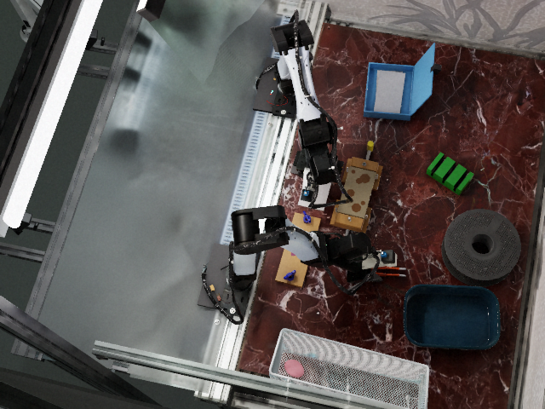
Q1. From where this photo was taken, how far away is the dark grey round spool at <462, 257>? [feet] Return JSON.
A1. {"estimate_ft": 7.1}

Q2. Roughly how far is the blue bin at <451, 326> from the spotted board at <358, 178> in the actual scene? [feet] Return JSON.
A2. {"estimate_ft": 1.5}

Q3. What is the distance between the camera and the point at <305, 5>? [feet] Return JSON.
A3. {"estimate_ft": 8.4}

Q4. distance from camera to the box at <411, 90>? [feet] Return JSON.
A4. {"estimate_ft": 7.8}

Q5. What depth does the camera see the slotted green block at <453, 177> at? [feet] Return JSON.
A5. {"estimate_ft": 7.4}

